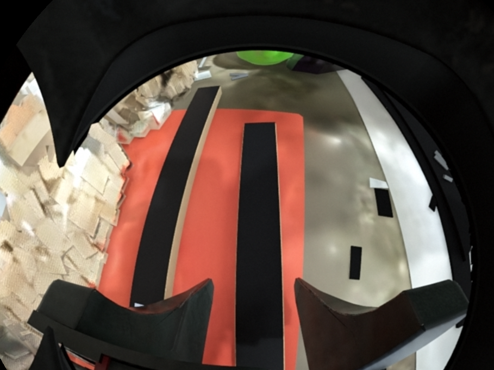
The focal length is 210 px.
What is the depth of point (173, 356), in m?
0.068
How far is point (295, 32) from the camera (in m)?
0.013
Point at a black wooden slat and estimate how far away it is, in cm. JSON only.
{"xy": [266, 319], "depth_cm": 15.4}
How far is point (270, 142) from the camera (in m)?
0.230
